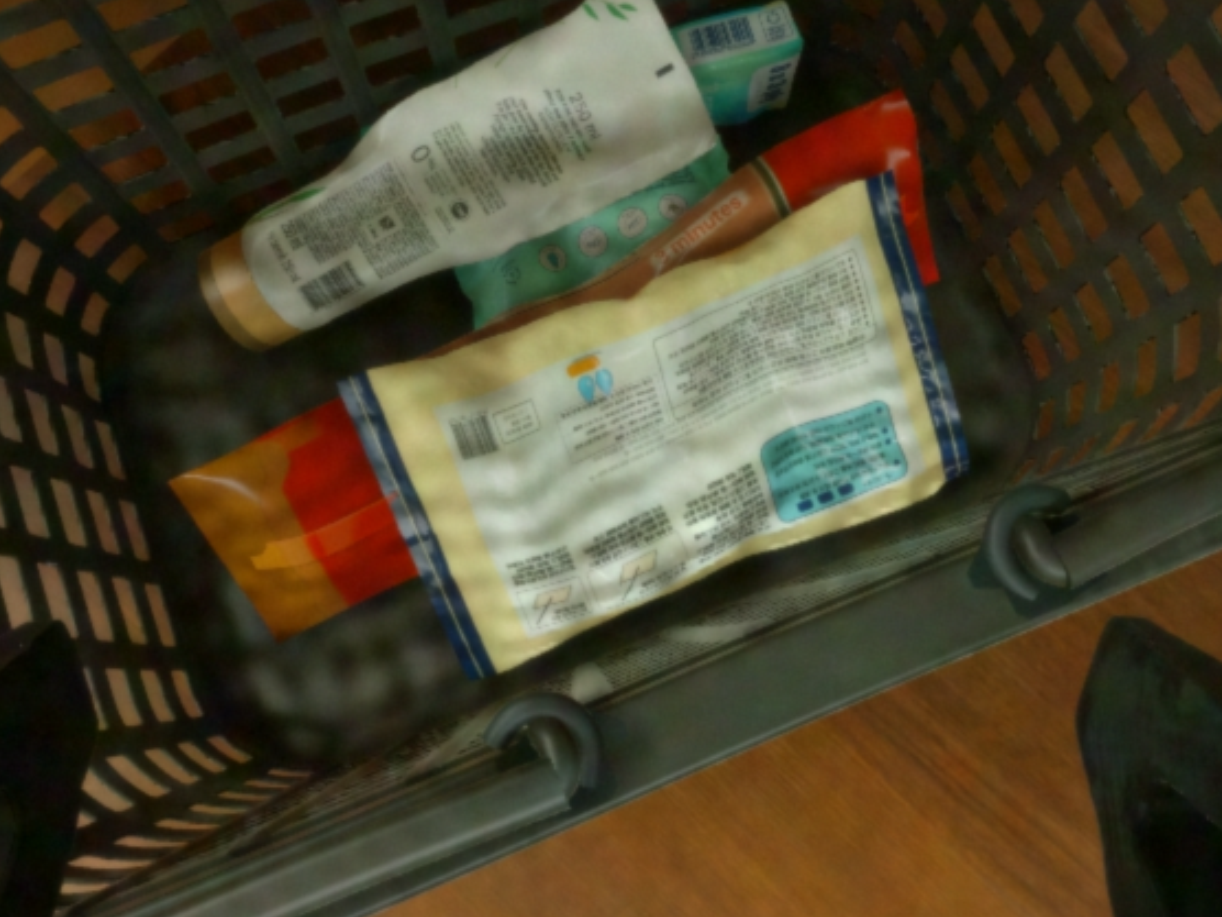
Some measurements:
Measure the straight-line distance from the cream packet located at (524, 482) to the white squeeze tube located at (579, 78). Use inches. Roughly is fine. 6 inches
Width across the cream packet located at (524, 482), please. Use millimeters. 111 millimeters
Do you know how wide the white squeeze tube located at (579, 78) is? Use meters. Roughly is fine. 0.07 meters
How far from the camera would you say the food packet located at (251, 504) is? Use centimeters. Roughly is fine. 38 centimeters
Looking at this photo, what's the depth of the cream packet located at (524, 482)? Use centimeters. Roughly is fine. 39 centimeters
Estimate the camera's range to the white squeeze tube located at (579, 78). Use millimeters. 408 millimeters
